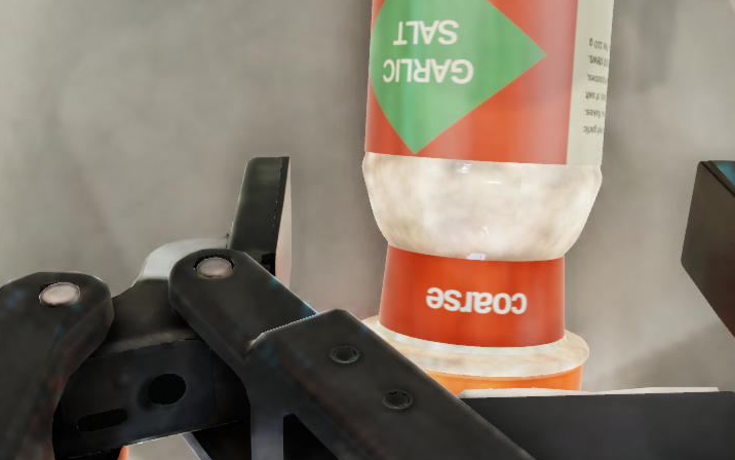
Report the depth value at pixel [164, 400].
11.8 centimetres
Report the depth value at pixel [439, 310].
16.2 centimetres
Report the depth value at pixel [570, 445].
9.4 centimetres
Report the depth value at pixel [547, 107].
15.3 centimetres
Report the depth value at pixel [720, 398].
10.1 centimetres
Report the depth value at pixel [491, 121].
15.2 centimetres
